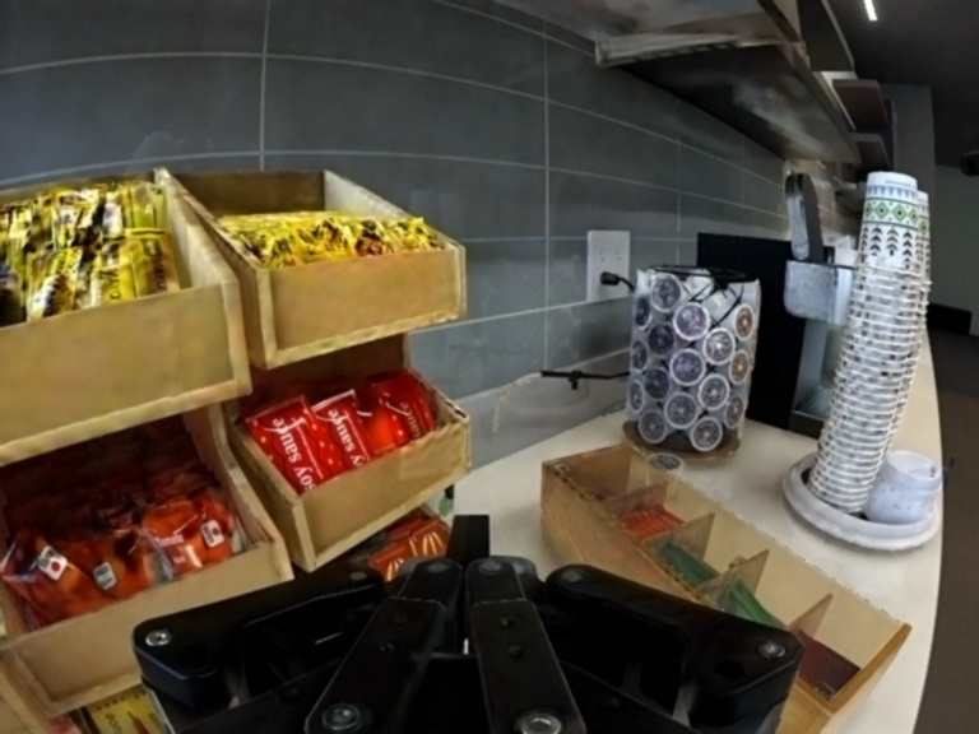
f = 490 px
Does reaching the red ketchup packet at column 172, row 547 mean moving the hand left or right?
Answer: left
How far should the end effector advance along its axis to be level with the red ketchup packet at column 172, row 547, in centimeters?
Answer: 6.0
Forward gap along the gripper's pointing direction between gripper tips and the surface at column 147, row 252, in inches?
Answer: 2.2
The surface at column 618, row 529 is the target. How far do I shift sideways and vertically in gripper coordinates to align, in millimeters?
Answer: right: 110, down: 87
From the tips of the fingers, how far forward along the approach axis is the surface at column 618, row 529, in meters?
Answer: 0.209
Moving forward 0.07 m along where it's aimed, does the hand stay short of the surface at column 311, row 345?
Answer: Yes.
